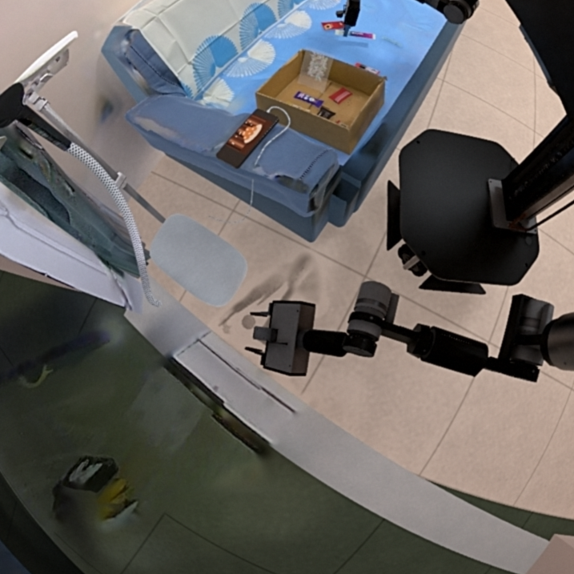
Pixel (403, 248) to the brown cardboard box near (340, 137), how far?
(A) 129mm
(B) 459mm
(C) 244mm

B

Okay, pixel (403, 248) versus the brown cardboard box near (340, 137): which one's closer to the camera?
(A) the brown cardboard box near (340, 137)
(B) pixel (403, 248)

A

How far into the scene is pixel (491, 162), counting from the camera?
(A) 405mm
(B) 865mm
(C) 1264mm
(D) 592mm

B

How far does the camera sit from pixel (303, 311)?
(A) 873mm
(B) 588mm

B

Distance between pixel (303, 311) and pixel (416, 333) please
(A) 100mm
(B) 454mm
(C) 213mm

C

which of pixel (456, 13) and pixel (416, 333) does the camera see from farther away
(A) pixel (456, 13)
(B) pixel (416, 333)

A

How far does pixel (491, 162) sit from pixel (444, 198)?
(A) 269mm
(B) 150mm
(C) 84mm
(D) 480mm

A

